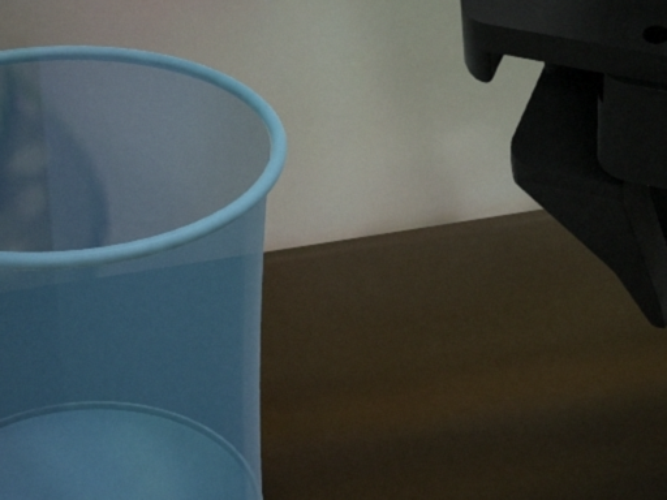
How far into the scene is point (x=314, y=254), counting from the camera?
Answer:
Roughly 446 millimeters from the viewpoint.
Does point (x=347, y=327) fall at a range of less than 190 millimeters from the camera?
Answer:
No.
Estimate the distance between the camera and point (x=263, y=186).
Answer:
Roughly 279 millimeters from the viewpoint.
Need depth of point (x=427, y=434) from the camera.
Answer:
Depth: 375 millimeters.
Distance of point (x=635, y=408) from the lens?
Answer:
387 millimeters, roughly.
Is it the case that point (x=517, y=175) is closer to the camera than point (x=559, y=417)?
Answer:
Yes.
How far apart, point to point, are point (x=263, y=186) and point (x=635, y=408)?
Answer:
About 149 millimeters.
